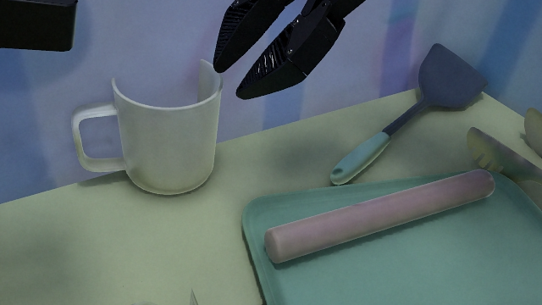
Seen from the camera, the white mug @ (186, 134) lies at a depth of 42.1 cm.
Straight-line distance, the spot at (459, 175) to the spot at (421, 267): 11.6 cm.
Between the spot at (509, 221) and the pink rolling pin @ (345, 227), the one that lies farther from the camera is the spot at (509, 221).
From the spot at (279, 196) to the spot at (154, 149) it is 12.8 cm.
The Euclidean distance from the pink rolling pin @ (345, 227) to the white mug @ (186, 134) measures 16.2 cm.
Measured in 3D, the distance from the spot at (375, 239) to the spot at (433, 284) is 6.3 cm.
